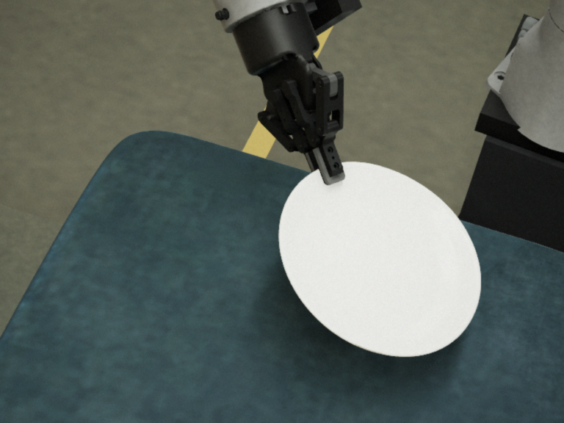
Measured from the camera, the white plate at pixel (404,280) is 1.4 m away.
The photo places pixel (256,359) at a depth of 1.4 m.
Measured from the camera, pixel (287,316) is 1.5 m away.
